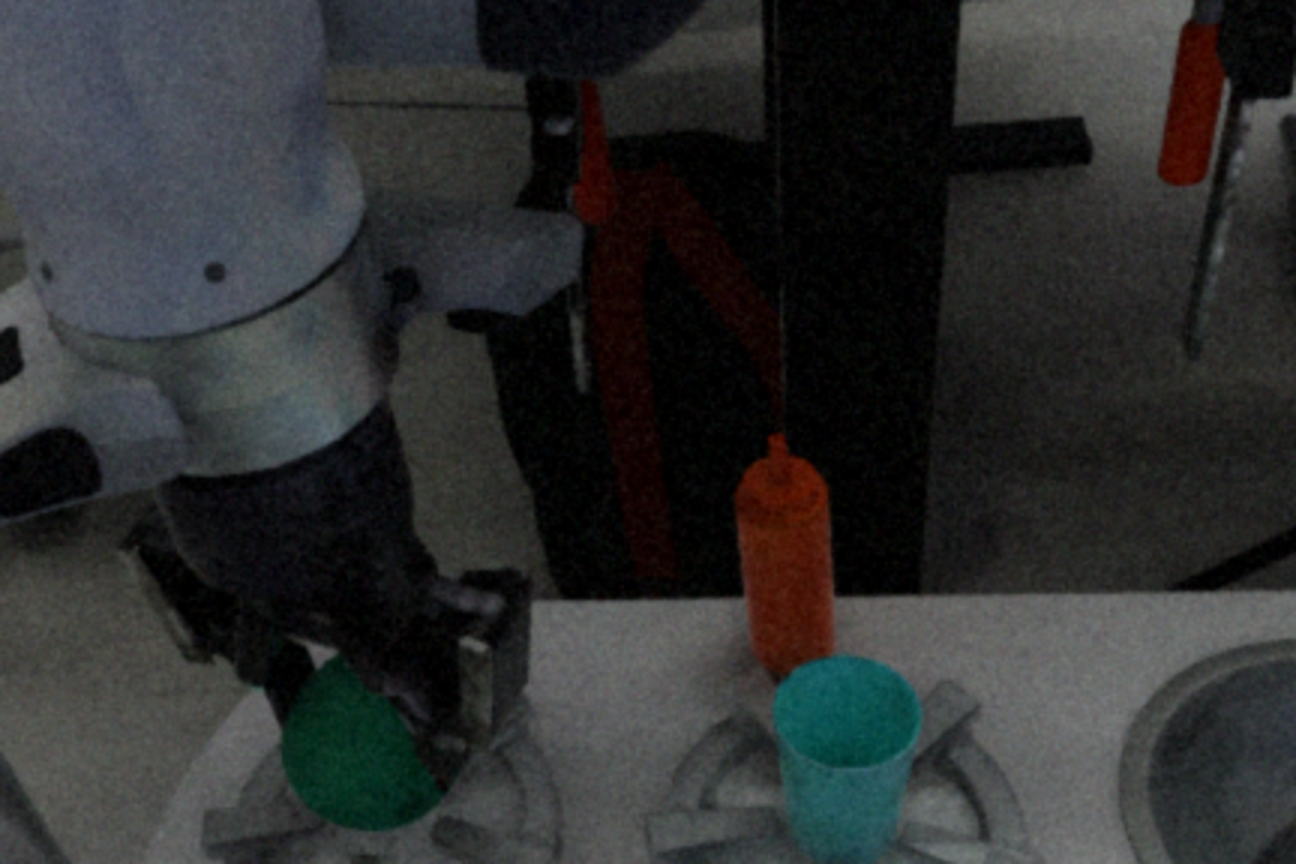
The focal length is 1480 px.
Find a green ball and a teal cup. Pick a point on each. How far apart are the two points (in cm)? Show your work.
Green ball: pixel (370, 787), depth ≈ 51.1 cm
Teal cup: pixel (862, 754), depth ≈ 54.0 cm
Offset in the image plane ≈ 17.7 cm
Depth offset = 54.0 − 51.1 = 2.9 cm
Distance = √(offset in the image plane² + depth offset²) = √(17.7² + 2.9²) = 17.9 cm
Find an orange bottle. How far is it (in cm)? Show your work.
Position in the image: (802, 583)
Opposite edges: (744, 593), (833, 588)
Span in the image = √((833 − 744)² + (593 − 588)²) = 89 px
Actual span ≈ 3.5 cm
Distance = focal length × actual span / span in the image = 1480 × 3.5 / 89 = 58.2 cm
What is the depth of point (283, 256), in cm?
35.2
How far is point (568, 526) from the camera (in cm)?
117.0
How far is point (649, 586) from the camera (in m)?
1.208
